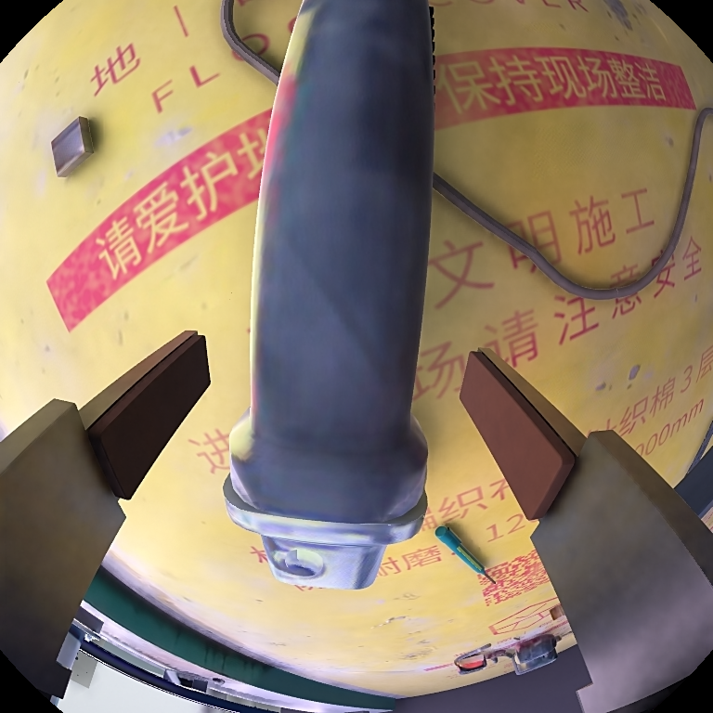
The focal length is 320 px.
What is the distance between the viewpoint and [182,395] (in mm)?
66

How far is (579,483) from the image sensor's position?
0.127 feet

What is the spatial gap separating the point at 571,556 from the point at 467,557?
10.21 inches

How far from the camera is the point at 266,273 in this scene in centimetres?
8.2

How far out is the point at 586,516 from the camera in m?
0.035

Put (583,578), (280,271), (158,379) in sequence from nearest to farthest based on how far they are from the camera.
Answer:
1. (583,578)
2. (158,379)
3. (280,271)

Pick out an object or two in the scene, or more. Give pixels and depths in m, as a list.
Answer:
- grey power cord (671, 246): 0.136 m

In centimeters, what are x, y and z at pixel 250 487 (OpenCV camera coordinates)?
(-3.3, 4.1, 9.0)

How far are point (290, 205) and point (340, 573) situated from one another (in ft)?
0.439

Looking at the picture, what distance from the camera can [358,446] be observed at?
3.53 inches

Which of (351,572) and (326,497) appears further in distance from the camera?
(351,572)

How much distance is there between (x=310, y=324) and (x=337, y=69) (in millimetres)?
76

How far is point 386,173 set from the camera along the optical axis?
0.239 ft

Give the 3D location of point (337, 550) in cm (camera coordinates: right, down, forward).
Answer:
(-0.7, 7.3, 10.4)

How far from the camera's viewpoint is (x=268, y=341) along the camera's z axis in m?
0.086

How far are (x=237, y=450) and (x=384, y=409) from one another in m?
0.048

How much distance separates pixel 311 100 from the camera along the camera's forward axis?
67 mm

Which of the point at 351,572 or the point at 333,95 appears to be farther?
the point at 351,572
